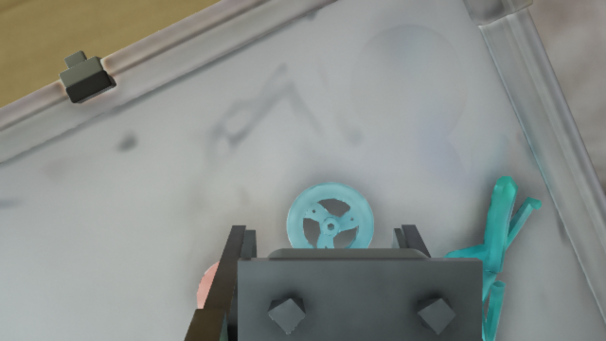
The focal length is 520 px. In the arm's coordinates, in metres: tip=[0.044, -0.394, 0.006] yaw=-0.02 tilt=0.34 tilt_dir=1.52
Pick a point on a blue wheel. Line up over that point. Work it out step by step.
Blue wheel: at (343, 194)
Where the gripper would land: (319, 229)
Error right in the picture: about 0.008 m
Error up in the picture: about 0.013 m
Picture right, in the arm's axes = (cos(yaw), sin(yaw)) = (cos(-0.02), sin(-0.02)) = (1.000, -0.020)
Picture up, in the arm's axes = (-sin(yaw), cos(yaw)) = (0.020, 1.000)
Move = error right * picture right + error up * picture up = 0.008 * (1.000, -0.020) + 0.013 * (0.020, 1.000) = (0.008, 0.013) m
Target = tip + move = (0.044, -0.394) + (0.008, 0.013) = (0.052, -0.381) m
Distance to move = sqrt(0.008^2 + 0.013^2) = 0.015 m
Lined up to begin with (within 0.02 m)? 0.015 < 0.02, so yes
